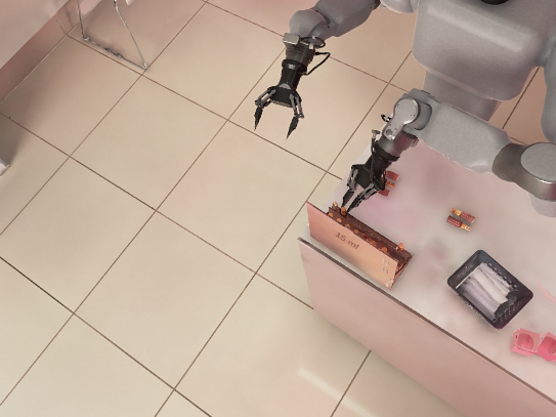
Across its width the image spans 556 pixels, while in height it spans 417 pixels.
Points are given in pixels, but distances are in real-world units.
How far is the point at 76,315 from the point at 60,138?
34.87 inches

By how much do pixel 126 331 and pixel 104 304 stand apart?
0.502ft

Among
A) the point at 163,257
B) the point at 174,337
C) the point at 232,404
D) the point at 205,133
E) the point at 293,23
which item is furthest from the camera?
the point at 205,133

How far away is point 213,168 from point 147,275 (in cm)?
55.1

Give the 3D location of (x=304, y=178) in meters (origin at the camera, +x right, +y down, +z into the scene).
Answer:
(0.116, -0.129, 2.352)

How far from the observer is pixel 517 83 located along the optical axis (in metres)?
1.209

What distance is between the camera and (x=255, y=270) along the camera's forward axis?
2200 millimetres

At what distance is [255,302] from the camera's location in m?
2.143

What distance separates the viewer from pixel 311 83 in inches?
100.86

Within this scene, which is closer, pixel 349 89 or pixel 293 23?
pixel 293 23

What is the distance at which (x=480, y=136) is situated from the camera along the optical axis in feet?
3.492

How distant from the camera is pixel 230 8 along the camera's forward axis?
2.821 meters

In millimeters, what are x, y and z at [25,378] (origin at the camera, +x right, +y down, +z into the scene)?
(-994, 668, 2121)

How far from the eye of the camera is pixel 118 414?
202.2 cm

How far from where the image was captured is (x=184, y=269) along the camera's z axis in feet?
7.338

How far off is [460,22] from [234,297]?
54.14 inches

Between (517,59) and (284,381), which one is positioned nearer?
(517,59)

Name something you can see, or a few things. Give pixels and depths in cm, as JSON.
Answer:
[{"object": "display rack", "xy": [362, 256], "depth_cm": 126.0}, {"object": "black plastic basket", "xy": [516, 298], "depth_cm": 126.8}]
